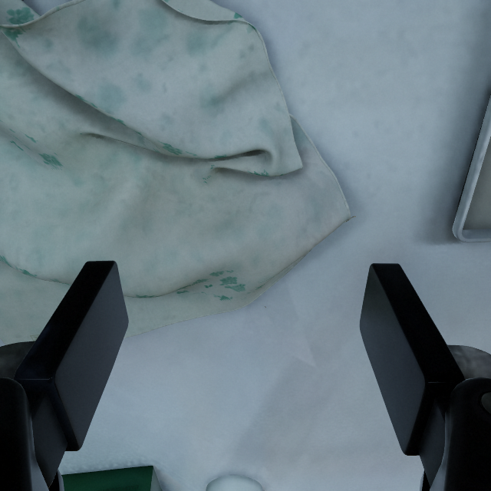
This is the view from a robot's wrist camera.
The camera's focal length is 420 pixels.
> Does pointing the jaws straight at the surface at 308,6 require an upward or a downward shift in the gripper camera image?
Up.
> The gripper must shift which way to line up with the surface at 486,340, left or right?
Right.
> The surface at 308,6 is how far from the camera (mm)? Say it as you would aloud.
Two hundred twenty-five millimetres.
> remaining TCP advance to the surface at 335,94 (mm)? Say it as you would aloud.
One hundred sixty-seven millimetres.
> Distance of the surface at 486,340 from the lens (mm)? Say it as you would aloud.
Three hundred fifty-four millimetres.
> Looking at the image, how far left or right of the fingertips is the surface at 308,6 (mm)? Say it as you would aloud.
Thirty-four millimetres right.
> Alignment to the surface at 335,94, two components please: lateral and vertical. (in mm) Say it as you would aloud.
Fifty-three millimetres right / thirteen millimetres up.
